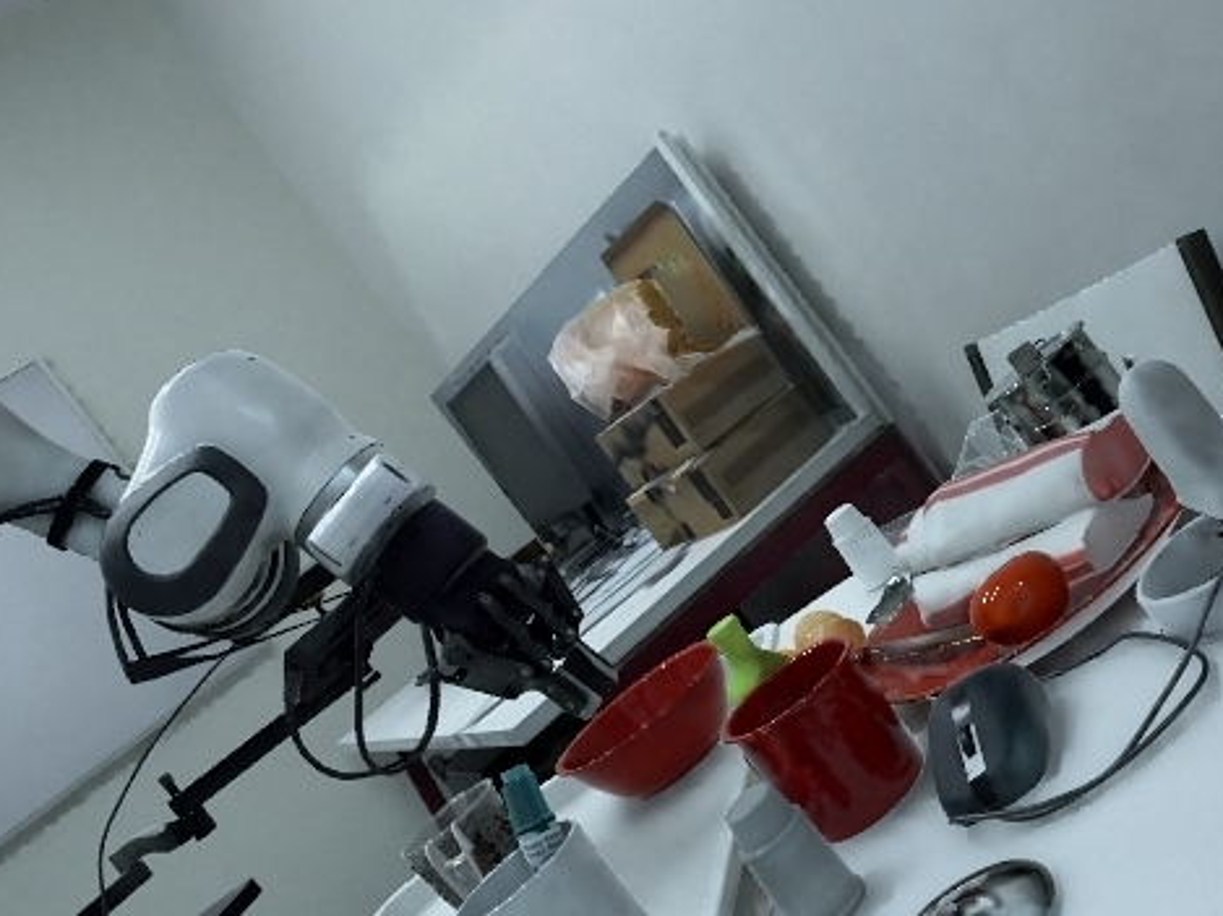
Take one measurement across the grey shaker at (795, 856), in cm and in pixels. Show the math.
True span ~ 3.8 cm
Edges: (761, 887), (821, 834)
Apparent span = sqrt((821 - 761)**2 + (887 - 834)**2) = 80 px
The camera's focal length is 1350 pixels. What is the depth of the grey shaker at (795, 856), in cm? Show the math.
Distance from the camera = focal length * true span / apparent span = 1350 * 3.8 / 80 = 64.1 cm
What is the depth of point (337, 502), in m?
0.857
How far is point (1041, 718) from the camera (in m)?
0.674
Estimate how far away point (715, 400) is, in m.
2.071
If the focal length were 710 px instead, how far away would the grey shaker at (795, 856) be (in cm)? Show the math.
Distance from the camera = focal length * true span / apparent span = 710 * 3.8 / 80 = 33.7 cm
